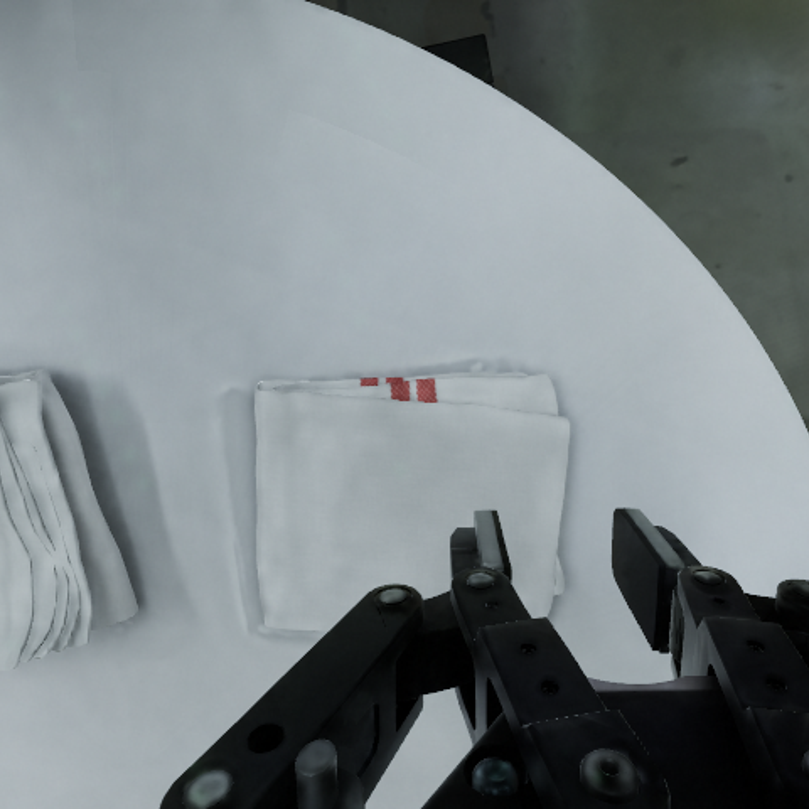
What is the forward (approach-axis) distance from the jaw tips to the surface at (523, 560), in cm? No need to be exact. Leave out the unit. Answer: 15
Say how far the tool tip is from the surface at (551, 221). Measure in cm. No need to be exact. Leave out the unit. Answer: 19
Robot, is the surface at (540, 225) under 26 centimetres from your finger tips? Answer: yes
